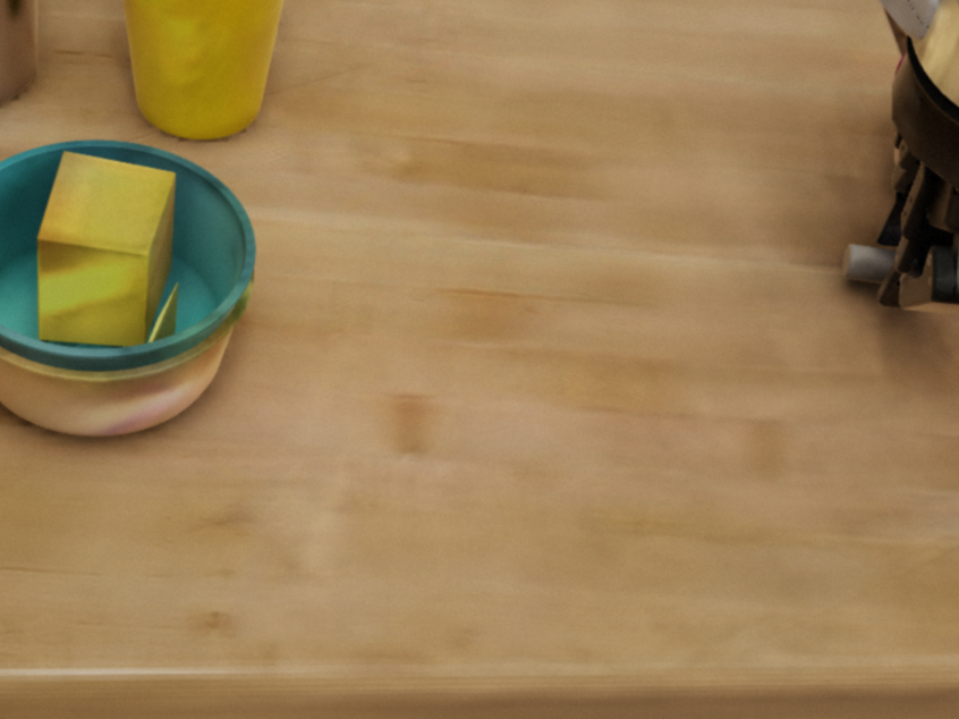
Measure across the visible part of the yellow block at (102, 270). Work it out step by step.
Actual size ≈ 7.4 cm
Endpoints: (97, 344), (111, 160)
Size in the image = √((111 − 97)² + (344 − 160)²) = 185 px
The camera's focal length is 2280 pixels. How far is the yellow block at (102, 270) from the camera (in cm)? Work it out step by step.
Distance = focal length × actual size / size in the image = 2280 × 7.4 / 185 = 91.2 cm
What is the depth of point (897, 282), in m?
1.004
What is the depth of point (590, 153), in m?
1.067
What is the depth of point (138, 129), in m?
1.032
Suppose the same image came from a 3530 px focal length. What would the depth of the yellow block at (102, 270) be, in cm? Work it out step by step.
Distance = focal length × actual size / size in the image = 3530 × 7.4 / 185 = 141.2 cm
